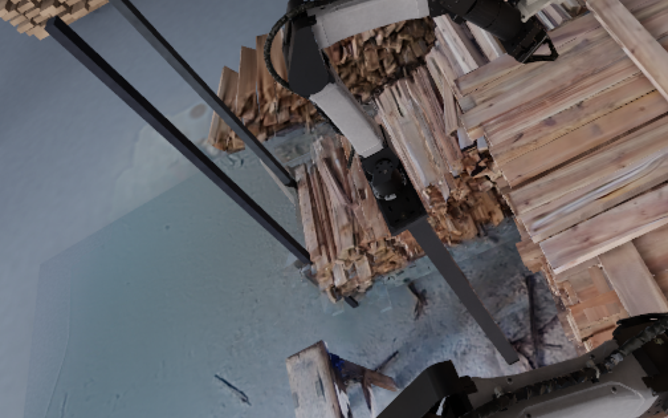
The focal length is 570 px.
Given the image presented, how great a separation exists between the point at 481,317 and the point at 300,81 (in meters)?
1.072

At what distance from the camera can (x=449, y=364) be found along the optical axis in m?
0.490

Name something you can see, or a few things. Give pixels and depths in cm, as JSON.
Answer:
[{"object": "bundle slat", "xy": [644, 106], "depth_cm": 95.0}, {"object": "black steel rack beam", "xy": [227, 183], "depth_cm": 175.4}, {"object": "wood slat", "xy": [643, 291], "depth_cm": 82.8}]

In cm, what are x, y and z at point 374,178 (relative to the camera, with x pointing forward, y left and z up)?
(109.5, -8.0, 6.0)

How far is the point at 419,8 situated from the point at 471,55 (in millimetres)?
851

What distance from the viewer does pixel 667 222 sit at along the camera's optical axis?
850 millimetres

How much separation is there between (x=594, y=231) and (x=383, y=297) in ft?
4.863

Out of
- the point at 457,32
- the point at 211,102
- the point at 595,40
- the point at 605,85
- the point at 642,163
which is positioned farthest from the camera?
the point at 211,102

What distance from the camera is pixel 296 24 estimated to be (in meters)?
0.826

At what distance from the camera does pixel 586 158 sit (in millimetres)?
954

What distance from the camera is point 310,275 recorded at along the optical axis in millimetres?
2212

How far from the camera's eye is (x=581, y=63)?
3.472 feet

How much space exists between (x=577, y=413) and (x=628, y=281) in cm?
44.7

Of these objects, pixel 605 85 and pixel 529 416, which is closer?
pixel 529 416

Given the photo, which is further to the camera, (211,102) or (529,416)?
(211,102)

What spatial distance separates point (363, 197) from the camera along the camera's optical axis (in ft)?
6.856

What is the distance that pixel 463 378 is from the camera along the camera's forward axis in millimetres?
483

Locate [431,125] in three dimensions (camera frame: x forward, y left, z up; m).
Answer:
(1.979, -0.348, 0.298)
